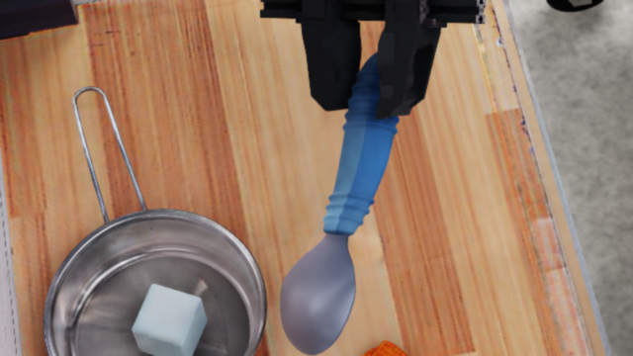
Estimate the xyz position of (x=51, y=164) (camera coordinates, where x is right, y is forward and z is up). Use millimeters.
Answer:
(-127, 848, 6)

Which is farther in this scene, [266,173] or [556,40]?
[556,40]

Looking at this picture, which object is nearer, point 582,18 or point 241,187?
point 241,187

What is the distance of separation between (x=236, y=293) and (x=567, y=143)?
0.68 m

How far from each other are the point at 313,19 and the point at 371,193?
0.08 metres

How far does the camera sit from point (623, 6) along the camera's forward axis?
1493 millimetres

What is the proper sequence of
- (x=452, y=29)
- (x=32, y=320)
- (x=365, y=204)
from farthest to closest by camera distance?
(x=452, y=29), (x=32, y=320), (x=365, y=204)

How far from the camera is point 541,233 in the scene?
2.675 feet

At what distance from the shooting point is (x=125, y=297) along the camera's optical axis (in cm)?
81.2

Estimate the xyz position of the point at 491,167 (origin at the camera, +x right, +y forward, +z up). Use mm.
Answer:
(82, 833, 5)

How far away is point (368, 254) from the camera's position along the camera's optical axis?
816 mm

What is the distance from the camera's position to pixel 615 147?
1.43 meters

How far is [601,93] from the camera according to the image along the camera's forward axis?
1.46 metres

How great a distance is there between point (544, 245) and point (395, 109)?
118mm

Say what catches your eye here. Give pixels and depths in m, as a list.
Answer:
- light blue cube (175, 311): 0.779 m
- spoon (319, 278): 0.720 m

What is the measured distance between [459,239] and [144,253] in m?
0.15

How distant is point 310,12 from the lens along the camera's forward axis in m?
0.75

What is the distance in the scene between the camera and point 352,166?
0.75 meters
